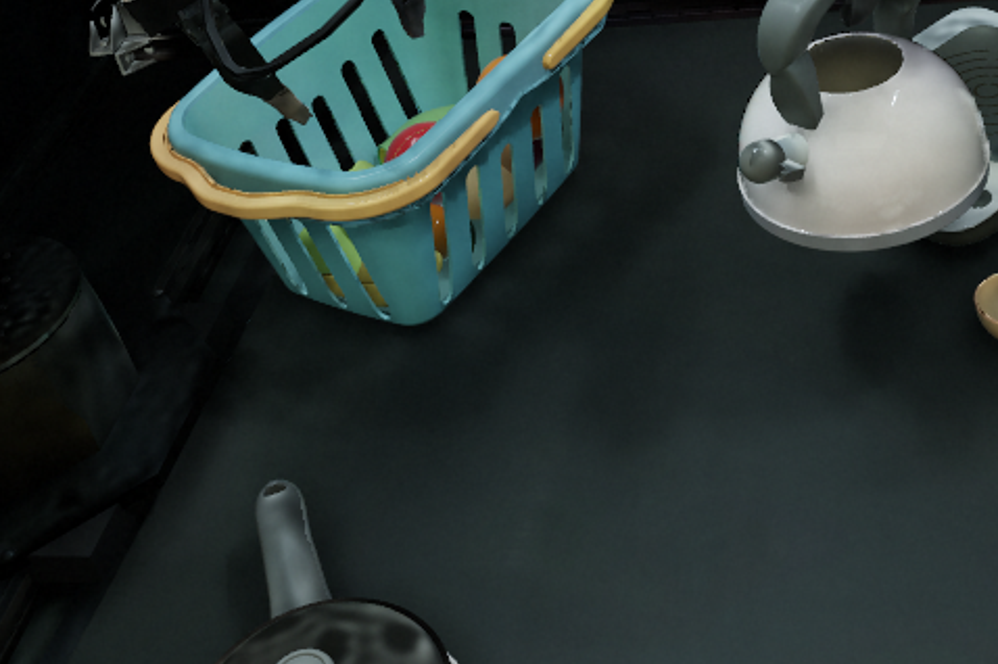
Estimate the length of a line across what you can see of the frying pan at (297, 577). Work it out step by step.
Actual span ≈ 2.3 cm
Edges: (261, 552), (310, 538)
Span in pixels = sqrt((310 - 261)^2 + (552 - 538)^2) = 51 px
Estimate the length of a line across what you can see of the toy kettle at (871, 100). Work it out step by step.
Actual span ≈ 10.9 cm
Edges: (747, 100), (974, 100)
Span in pixels = 974 - 747 = 227 px
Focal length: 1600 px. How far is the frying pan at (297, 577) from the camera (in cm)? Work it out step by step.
Distance from the camera = focal length * actual span / span in pixels = 1600 * 2.3 / 51 = 72.2 cm
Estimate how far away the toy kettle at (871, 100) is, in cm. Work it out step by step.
Distance from the camera = focal length * actual span / span in pixels = 1600 * 10.9 / 227 = 76.8 cm
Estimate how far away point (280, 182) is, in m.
0.828
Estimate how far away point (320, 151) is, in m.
0.986
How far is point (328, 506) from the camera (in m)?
0.808
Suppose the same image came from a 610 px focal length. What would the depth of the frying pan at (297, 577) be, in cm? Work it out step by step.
Distance from the camera = focal length * actual span / span in pixels = 610 * 2.3 / 51 = 27.5 cm
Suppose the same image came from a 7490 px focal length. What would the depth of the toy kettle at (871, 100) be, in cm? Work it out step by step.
Distance from the camera = focal length * actual span / span in pixels = 7490 * 10.9 / 227 = 359.7 cm
